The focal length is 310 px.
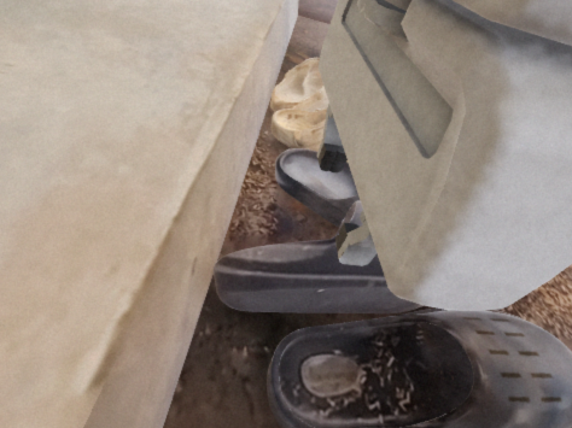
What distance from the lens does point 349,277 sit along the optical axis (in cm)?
24.0

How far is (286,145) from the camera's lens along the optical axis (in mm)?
512

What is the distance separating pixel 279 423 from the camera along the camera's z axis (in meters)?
0.23

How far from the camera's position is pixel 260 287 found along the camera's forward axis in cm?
23.7

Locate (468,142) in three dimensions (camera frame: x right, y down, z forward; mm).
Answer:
(40, -16, 70)

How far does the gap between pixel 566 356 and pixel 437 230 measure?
318 mm

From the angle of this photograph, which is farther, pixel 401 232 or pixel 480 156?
pixel 401 232

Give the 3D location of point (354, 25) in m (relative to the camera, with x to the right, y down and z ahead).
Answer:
(0.039, -0.106, 0.174)

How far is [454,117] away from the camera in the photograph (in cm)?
8.3

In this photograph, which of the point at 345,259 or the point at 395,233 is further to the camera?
the point at 345,259

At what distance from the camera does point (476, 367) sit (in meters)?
0.24

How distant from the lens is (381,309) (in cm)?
31.0

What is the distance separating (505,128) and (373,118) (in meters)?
0.07

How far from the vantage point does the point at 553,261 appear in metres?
0.08

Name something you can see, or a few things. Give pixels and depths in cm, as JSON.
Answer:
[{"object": "dark clog", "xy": [316, 380], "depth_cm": 25.2}]

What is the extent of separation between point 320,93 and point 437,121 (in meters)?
0.52

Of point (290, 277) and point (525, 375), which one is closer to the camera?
point (290, 277)

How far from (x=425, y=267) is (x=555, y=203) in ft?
0.10
